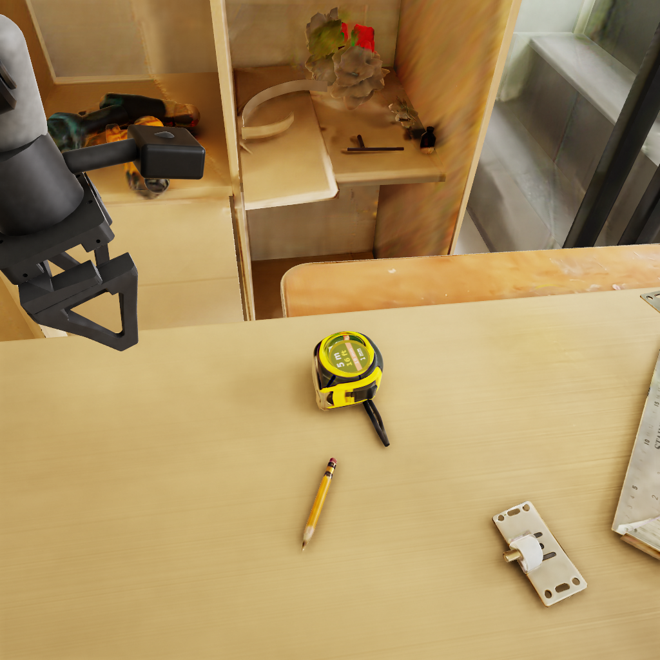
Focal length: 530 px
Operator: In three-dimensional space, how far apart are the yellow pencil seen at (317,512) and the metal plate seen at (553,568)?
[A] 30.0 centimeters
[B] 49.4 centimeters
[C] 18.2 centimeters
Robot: C
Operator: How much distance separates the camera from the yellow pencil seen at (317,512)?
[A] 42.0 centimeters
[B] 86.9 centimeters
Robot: A
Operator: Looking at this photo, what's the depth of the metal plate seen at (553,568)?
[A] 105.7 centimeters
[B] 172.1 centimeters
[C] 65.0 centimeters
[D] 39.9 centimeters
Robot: D
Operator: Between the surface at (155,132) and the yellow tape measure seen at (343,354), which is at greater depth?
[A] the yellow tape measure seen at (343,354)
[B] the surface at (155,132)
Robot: A
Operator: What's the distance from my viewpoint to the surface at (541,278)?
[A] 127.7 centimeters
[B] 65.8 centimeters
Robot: B
